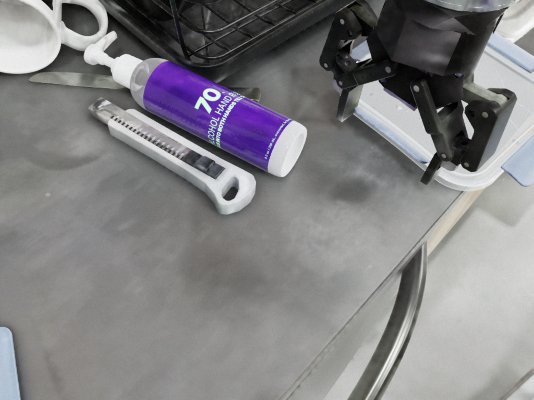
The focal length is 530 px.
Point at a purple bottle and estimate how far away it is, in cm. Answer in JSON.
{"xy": [267, 140], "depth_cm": 41.1}
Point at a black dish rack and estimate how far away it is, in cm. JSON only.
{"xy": [238, 21], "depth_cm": 42.7}
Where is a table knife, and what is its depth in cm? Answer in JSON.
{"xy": [97, 80], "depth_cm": 48.9}
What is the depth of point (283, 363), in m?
0.358
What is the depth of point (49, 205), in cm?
41.5
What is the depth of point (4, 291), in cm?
37.3
